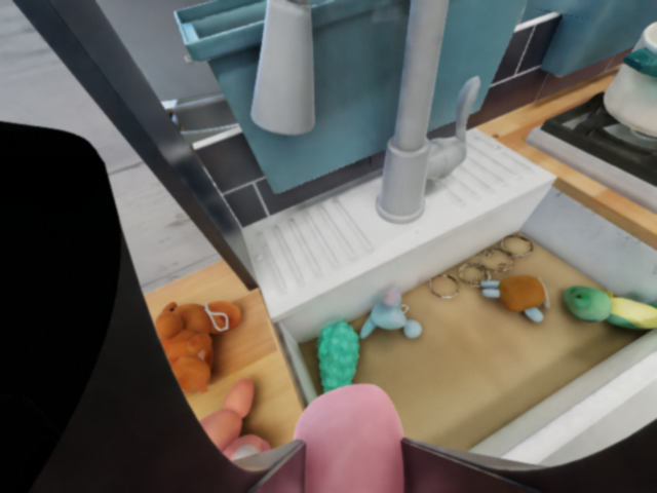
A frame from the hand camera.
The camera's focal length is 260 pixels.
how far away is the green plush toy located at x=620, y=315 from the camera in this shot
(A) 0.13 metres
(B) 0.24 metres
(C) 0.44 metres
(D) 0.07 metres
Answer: B
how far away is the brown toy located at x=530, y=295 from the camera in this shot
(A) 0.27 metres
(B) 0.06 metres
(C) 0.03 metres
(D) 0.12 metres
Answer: A
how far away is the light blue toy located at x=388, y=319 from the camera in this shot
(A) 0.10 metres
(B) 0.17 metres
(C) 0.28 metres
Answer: C
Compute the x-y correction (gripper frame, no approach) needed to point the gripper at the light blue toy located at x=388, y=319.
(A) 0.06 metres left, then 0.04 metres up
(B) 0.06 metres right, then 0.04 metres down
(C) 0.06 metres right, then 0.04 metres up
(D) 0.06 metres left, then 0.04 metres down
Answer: B
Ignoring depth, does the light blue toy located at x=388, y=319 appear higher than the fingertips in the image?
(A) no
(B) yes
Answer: B
